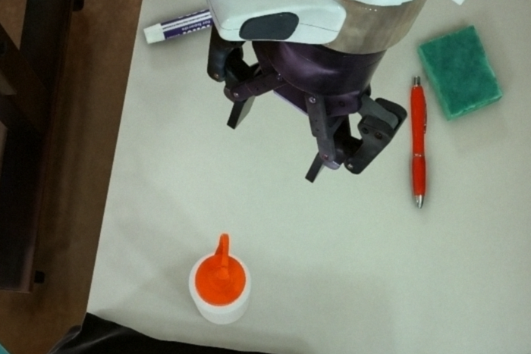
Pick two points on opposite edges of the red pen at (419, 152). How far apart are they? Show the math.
True size ≈ 13.8 cm
Edge pixels: (418, 75), (420, 208)
Size in pixels = √((420 - 418)² + (208 - 75)²) = 133 px
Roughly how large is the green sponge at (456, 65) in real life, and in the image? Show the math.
True size ≈ 8.4 cm
Edge pixels: (444, 35), (476, 110)
Size in pixels = √((476 - 444)² + (110 - 35)²) = 82 px
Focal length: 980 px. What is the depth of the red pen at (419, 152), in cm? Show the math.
Depth = focal length · true size / size in pixels = 980 · 13.8 / 133 = 101.7 cm
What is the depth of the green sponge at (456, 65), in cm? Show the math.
Depth = focal length · true size / size in pixels = 980 · 8.4 / 82 = 100.4 cm
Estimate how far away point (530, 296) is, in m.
0.980
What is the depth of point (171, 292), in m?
0.957
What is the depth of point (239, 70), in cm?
69.2
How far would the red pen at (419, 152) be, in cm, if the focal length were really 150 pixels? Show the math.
Depth = focal length · true size / size in pixels = 150 · 13.8 / 133 = 15.6 cm
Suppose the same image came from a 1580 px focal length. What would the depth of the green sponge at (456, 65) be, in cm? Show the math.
Depth = focal length · true size / size in pixels = 1580 · 8.4 / 82 = 161.9 cm
